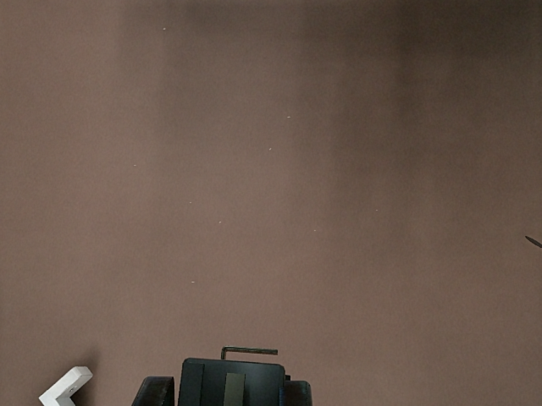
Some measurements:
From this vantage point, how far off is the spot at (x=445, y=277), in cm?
40.9 centimetres
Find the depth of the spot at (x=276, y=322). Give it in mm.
408 millimetres
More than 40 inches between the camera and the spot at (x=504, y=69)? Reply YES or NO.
NO
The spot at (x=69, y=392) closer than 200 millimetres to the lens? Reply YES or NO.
NO
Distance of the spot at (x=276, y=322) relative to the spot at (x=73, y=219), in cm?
15.1 centimetres
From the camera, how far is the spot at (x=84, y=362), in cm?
40.8 centimetres
